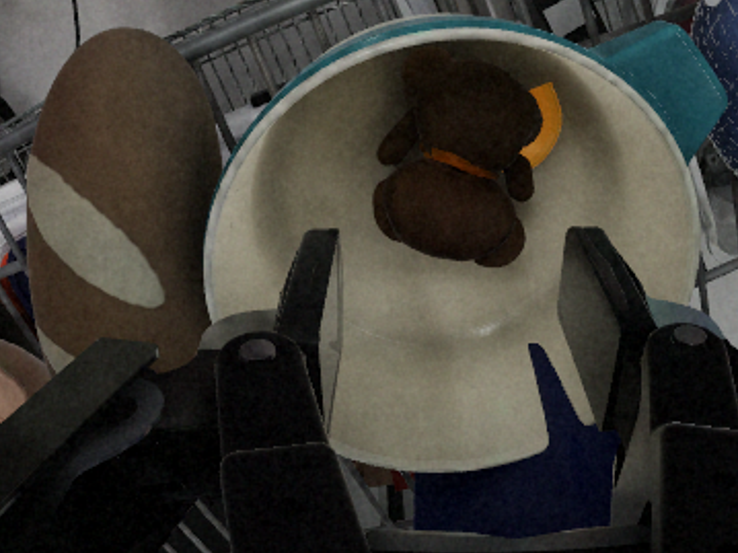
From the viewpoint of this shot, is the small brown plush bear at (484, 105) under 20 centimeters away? yes
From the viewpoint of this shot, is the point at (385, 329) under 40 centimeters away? yes
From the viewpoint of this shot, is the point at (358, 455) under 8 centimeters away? no
